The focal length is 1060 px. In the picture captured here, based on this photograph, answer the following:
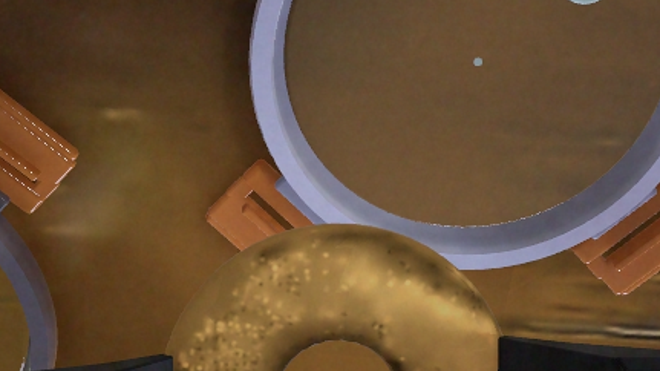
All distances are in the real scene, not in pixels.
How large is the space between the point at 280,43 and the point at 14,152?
0.253ft

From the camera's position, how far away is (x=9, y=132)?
0.28 m

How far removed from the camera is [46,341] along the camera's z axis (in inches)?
11.81

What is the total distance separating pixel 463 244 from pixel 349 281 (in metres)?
0.12

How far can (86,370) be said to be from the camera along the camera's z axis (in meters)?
0.15

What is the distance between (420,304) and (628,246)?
13.6 centimetres

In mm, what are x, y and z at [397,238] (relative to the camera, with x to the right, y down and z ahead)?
(12, 9, 183)

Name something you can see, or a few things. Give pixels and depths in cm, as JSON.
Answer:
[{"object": "ring biscuit", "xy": [239, 333], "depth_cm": 18.3}]

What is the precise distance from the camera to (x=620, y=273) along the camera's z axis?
303 millimetres

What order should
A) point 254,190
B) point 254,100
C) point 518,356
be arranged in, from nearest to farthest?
1. point 518,356
2. point 254,100
3. point 254,190

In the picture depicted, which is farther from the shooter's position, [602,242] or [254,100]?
[602,242]

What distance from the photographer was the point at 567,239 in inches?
11.34

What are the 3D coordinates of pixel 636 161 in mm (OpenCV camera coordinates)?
(83, -6, 286)

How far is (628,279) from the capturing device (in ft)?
0.99

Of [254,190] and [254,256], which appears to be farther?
[254,190]

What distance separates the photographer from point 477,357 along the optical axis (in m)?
0.19

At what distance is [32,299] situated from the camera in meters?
0.29
